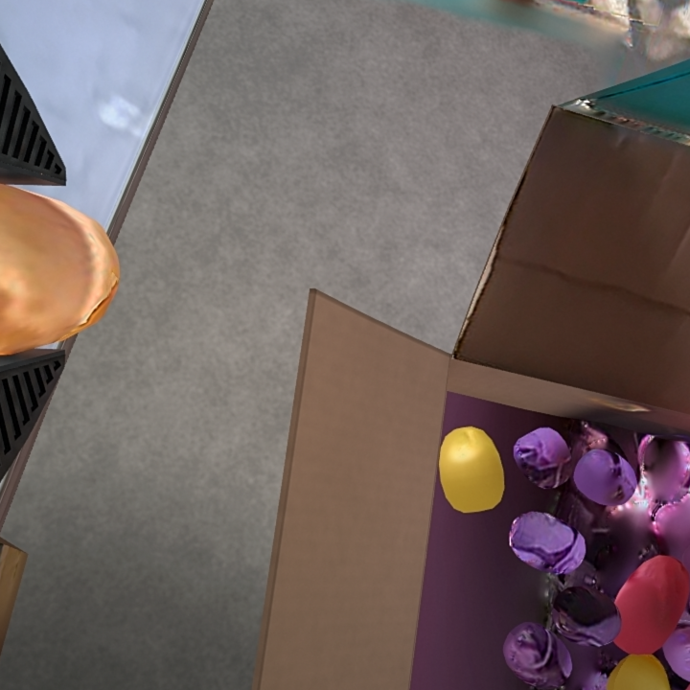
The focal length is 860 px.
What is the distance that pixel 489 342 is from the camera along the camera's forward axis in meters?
0.49

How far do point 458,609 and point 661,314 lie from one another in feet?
0.71

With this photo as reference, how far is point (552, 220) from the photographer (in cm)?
45.2

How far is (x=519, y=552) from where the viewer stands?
0.53 meters

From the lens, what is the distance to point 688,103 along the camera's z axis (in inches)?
16.65

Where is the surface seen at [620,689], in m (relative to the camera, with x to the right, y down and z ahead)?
(0.168, 0.210, 0.530)

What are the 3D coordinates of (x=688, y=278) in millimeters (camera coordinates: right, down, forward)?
(190, -37, 479)

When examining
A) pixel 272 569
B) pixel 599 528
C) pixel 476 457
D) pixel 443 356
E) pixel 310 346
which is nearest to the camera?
pixel 272 569

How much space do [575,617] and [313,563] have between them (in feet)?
0.75

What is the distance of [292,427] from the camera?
35.7 cm

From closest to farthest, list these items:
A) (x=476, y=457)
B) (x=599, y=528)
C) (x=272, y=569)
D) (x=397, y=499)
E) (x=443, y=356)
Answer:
1. (x=272, y=569)
2. (x=397, y=499)
3. (x=443, y=356)
4. (x=476, y=457)
5. (x=599, y=528)

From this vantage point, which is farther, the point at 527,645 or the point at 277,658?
the point at 527,645

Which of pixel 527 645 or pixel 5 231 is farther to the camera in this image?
pixel 527 645

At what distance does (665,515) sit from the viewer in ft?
1.96

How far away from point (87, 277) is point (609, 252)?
0.35m

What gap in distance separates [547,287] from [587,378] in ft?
0.23

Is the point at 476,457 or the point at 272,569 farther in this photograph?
the point at 476,457

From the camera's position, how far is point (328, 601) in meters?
0.38

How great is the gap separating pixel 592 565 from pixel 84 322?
46.2 cm

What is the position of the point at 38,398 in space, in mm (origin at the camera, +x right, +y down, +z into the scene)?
(-67, 12, 188)

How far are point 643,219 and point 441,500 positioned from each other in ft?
0.70

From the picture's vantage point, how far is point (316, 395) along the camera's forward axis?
14.63 inches

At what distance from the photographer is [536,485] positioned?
1.875ft
